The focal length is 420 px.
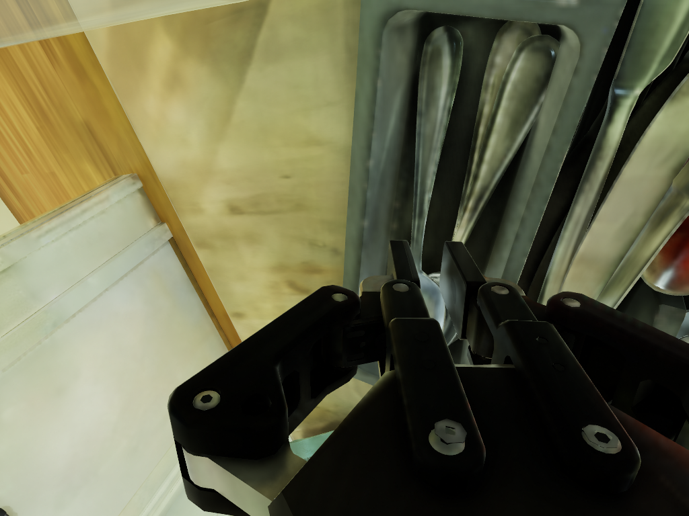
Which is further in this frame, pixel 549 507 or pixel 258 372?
pixel 258 372

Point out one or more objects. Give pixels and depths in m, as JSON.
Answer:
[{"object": "teaspoon", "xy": [445, 76], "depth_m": 0.167}, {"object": "knife", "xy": [632, 265], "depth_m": 0.163}]

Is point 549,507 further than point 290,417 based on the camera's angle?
No

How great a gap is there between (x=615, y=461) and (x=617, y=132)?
0.117 metres

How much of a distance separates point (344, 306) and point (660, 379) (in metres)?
0.077

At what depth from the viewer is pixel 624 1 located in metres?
0.110

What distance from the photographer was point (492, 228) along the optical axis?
0.204 metres

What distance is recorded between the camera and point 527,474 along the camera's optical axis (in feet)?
0.234

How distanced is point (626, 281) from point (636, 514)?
0.407ft

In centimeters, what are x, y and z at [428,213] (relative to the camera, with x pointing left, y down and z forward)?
(-4.2, -2.2, 21.3)

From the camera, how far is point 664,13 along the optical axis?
0.122m

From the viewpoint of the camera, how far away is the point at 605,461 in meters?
0.067

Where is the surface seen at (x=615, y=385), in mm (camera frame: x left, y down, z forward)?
(-75, 35, 116)

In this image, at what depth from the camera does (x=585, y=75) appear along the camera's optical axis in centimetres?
12.2

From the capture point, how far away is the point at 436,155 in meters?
0.178

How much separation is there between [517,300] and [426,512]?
70mm

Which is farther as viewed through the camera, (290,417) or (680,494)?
(290,417)

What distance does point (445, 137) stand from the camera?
0.188m
